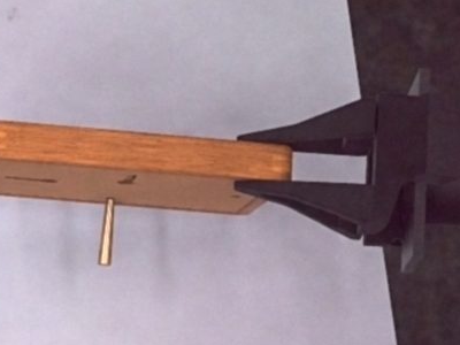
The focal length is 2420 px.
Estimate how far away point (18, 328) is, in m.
1.474
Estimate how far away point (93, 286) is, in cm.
147.3
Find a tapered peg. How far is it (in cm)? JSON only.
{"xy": [108, 220], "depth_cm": 140.4}
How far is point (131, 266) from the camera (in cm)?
147.3
